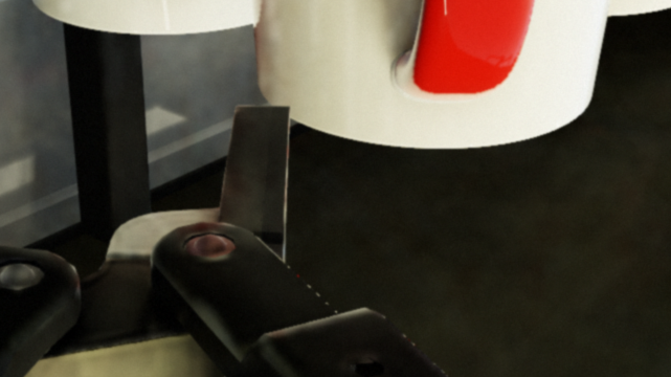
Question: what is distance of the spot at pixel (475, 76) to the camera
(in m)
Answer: The spot at pixel (475, 76) lies at roughly 0.198 m from the camera.

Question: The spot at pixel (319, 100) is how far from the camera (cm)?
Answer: The range from the camera to the spot at pixel (319, 100) is 23.8 cm.

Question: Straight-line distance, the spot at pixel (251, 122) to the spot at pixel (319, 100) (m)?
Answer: Measured in 3D, the distance from the spot at pixel (251, 122) to the spot at pixel (319, 100) is 0.085 m.

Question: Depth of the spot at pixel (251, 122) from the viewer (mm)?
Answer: From the viewpoint of this photo, the spot at pixel (251, 122) is 154 mm away.

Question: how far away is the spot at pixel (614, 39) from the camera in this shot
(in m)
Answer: The spot at pixel (614, 39) lies at roughly 0.858 m from the camera.

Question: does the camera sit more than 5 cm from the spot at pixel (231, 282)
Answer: yes

